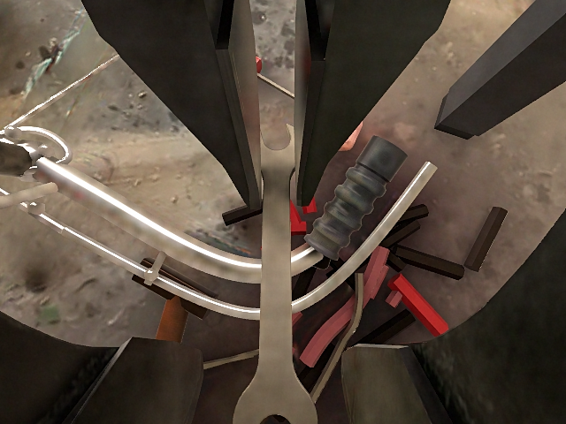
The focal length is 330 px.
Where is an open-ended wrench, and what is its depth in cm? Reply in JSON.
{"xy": [262, 393], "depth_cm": 9.6}
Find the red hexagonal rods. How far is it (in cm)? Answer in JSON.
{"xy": [315, 352], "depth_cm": 29.1}
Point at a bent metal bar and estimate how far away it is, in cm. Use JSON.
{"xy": [351, 325], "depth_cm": 29.0}
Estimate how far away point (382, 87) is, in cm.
7.6
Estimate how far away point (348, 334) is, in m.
0.294
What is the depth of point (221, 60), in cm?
6.9
